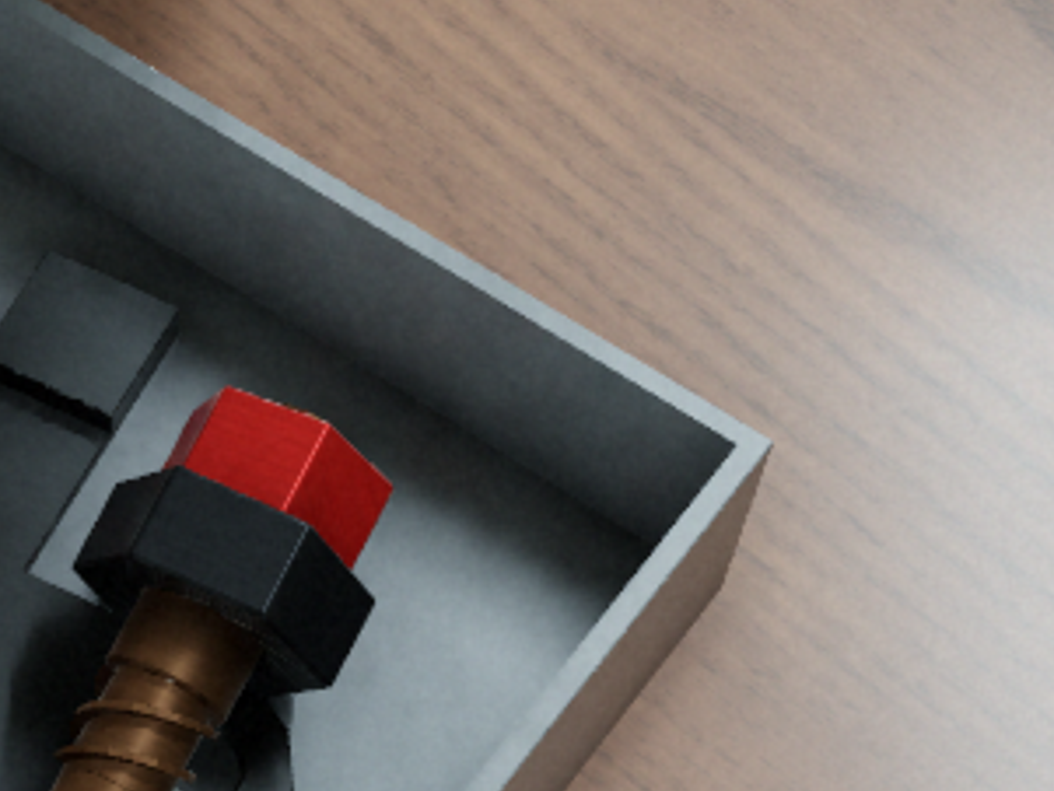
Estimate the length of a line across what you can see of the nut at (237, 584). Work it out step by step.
True span ≈ 4.2 cm
Endpoints: (102, 511), (352, 647)
Span in the image = √((352 − 102)² + (647 − 511)²) = 285 px
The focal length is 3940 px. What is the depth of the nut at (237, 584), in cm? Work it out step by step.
Depth = focal length × true span ÷ span in the image = 3940 × 4.2 ÷ 285 = 58.1 cm
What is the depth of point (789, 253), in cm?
66.0
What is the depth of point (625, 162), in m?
0.668
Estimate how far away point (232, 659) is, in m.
0.576
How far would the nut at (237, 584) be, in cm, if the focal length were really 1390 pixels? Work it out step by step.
Depth = focal length × true span ÷ span in the image = 1390 × 4.2 ÷ 285 = 20.5 cm
